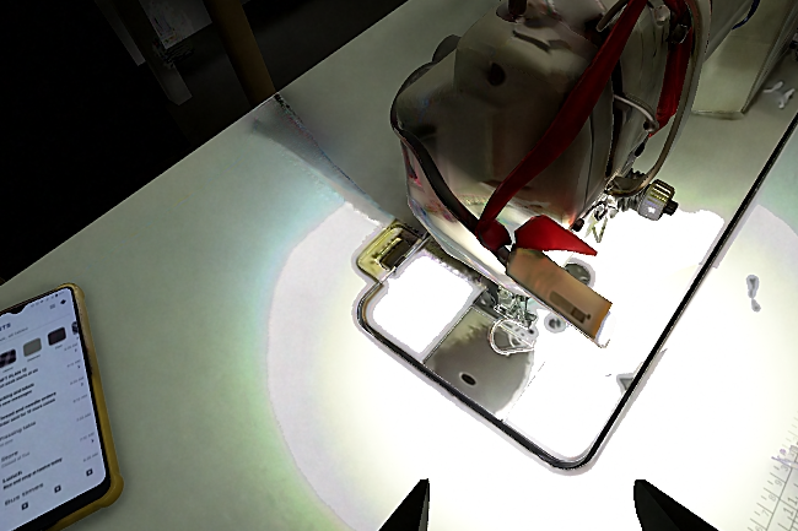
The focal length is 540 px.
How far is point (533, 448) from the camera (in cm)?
32.6
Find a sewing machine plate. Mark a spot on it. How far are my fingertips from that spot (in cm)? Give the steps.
Where the fingertips would meet: pixel (531, 488), depth ~ 11.7 cm
Sewing machine plate: pixel (507, 382), depth ~ 34.4 cm
Forward = object depth - fingertip depth = 34.4 - 11.7 = 22.7 cm
Right of the fingertips ~ 1.0 cm
Down from the fingertips ~ 3.3 cm
Distance = sqrt(forward**2 + right**2 + down**2) = sqrt(22.7**2 + 1.0**2 + 3.3**2) = 23.0 cm
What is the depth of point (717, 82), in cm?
45.8
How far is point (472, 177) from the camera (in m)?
0.240
